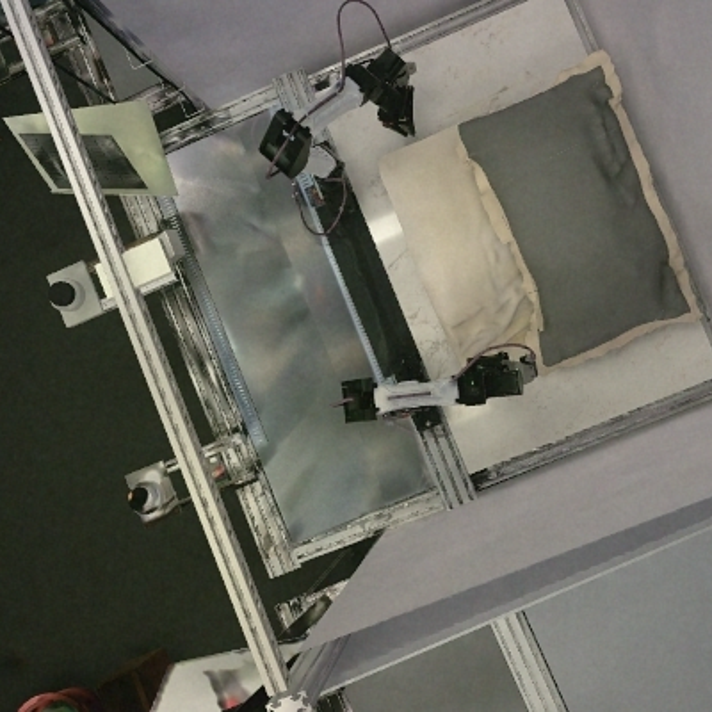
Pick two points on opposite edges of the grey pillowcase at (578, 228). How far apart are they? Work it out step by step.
Actual size: about 65.1 cm
Endpoints: (530, 96), (621, 345)
Apparent size = sqrt((621 - 530)^2 + (345 - 96)^2) = 265 px
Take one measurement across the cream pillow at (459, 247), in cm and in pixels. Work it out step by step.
Actual size: about 21.9 cm
Endpoints: (415, 266), (494, 233)
Apparent size = sqrt((494 - 415)^2 + (266 - 233)^2) = 86 px
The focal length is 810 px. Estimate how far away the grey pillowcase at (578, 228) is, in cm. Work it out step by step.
Distance from the camera = focal length * actual size / apparent size = 810 * 65.1 / 265 = 199.0 cm
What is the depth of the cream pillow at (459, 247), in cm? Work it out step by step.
Distance from the camera = focal length * actual size / apparent size = 810 * 21.9 / 86 = 206.3 cm
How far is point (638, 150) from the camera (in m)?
1.971
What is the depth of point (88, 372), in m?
3.015
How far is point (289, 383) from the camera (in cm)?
216.5
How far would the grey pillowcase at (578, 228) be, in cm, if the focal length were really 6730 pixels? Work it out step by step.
Distance from the camera = focal length * actual size / apparent size = 6730 * 65.1 / 265 = 1653.3 cm
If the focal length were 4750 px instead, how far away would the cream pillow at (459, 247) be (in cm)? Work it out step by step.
Distance from the camera = focal length * actual size / apparent size = 4750 * 21.9 / 86 = 1209.6 cm
